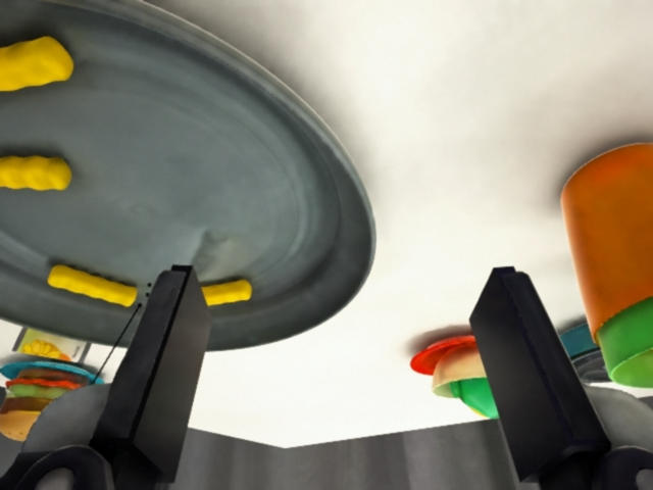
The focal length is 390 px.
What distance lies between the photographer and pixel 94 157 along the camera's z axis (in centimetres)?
18.2

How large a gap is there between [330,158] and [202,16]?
0.07 m

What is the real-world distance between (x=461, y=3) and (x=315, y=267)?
6.42 inches

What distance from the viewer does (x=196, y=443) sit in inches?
59.57

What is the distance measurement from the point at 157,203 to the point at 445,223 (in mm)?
164

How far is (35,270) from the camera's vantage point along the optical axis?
10.03 inches

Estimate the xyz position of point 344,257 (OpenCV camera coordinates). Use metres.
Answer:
(0.010, 0.007, 0.222)

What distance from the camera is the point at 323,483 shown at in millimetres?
1190

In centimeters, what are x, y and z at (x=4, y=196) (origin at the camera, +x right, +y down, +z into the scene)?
(-16.8, -2.5, 20.2)

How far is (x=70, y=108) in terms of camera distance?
0.16m

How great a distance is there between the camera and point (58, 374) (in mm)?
404

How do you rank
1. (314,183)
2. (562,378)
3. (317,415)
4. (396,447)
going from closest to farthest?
(562,378)
(314,183)
(317,415)
(396,447)

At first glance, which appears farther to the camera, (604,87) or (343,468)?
(343,468)

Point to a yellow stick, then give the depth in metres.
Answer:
(230, 292), 0.263 metres

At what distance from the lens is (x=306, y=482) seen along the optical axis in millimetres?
1204

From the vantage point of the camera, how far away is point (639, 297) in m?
0.14

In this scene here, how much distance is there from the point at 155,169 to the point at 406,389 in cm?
43.1

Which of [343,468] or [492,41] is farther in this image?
[343,468]
